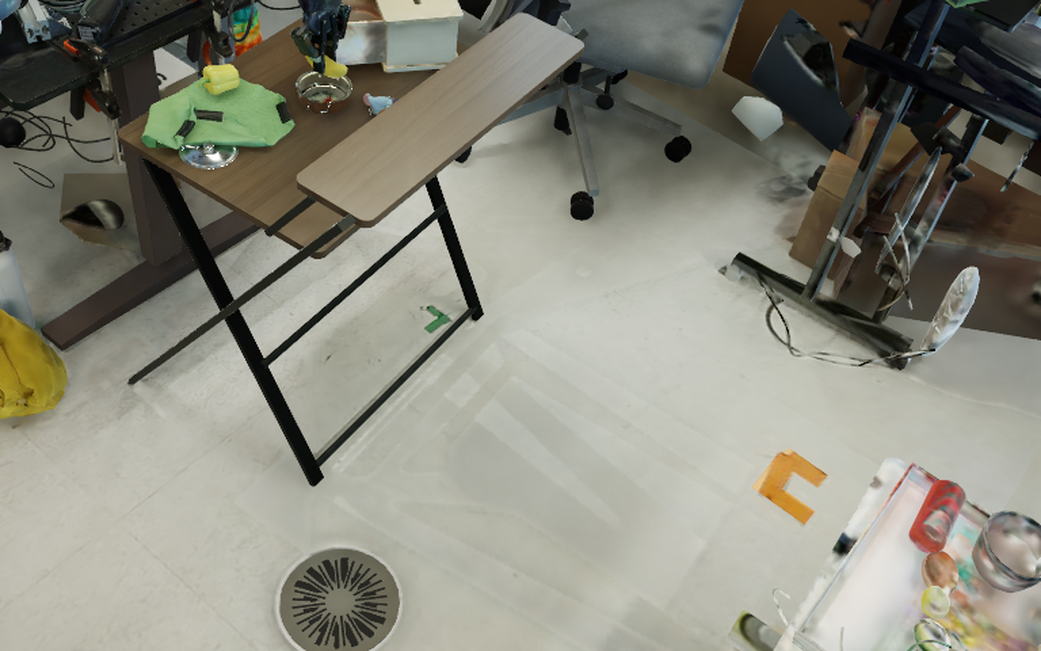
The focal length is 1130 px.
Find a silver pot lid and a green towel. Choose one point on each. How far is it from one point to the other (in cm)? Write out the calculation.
Silver pot lid: pixel (206, 156), depth ≈ 190.5 cm
Green towel: pixel (255, 113), depth ≈ 200.0 cm
Difference in the image plane ≈ 10.9 cm
Depth difference = 200.0 − 190.5 = 9.5 cm
Distance = √(difference in the image plane² + depth difference²) = √(10.9² + 9.5²) = 14.5 cm
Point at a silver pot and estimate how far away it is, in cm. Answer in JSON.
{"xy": [313, 84], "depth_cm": 207.2}
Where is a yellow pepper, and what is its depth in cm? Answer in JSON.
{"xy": [214, 84], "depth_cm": 199.1}
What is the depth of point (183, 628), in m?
2.091
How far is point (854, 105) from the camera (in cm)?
344.7
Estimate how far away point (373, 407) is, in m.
2.422
